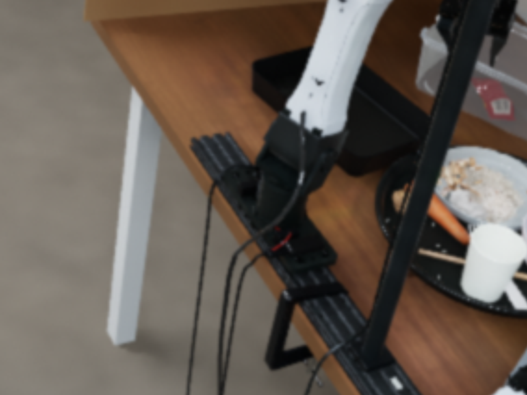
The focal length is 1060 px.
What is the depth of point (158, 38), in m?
1.70
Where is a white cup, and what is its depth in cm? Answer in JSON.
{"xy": [483, 266], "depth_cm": 135.4}
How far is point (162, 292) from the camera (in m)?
2.31
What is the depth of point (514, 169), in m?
1.64
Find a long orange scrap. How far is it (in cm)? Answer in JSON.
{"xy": [442, 217], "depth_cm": 149.2}
